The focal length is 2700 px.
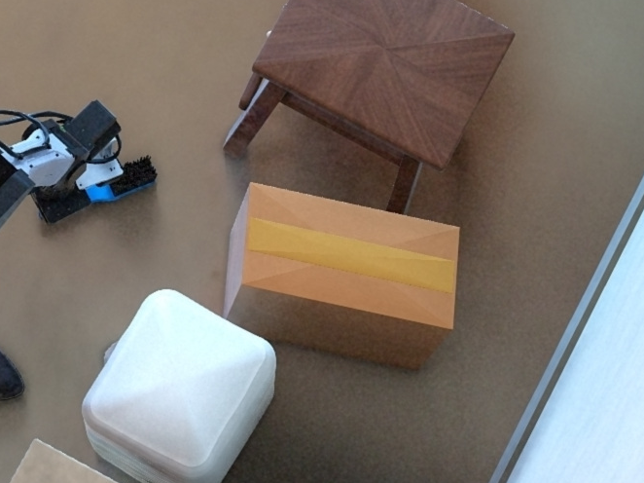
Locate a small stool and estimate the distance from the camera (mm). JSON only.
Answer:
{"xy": [345, 18], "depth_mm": 3599}

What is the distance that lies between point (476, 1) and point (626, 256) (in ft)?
1.620

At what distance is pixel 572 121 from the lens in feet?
12.953

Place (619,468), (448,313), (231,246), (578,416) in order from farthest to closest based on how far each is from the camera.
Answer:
(231,246)
(448,313)
(578,416)
(619,468)

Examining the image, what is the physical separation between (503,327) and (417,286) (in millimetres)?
346

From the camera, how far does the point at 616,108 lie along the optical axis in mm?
3961

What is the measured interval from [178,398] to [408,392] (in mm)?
469

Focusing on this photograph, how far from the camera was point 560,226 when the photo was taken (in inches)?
153.92

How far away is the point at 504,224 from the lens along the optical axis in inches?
153.54

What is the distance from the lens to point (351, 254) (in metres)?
3.552

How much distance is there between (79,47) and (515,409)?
81.3 centimetres

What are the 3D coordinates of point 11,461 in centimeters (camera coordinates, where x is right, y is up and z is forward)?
(-43.1, -30.4, 373.7)

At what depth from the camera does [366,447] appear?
3802mm

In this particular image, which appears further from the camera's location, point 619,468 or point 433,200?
point 433,200

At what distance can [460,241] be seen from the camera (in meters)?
3.886

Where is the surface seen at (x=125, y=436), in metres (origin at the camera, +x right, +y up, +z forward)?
(-0.251, -0.249, 3.450)

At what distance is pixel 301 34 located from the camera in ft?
11.765

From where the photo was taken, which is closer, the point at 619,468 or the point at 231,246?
the point at 619,468

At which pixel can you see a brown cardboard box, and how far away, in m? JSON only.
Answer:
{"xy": [307, 289], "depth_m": 3.535}
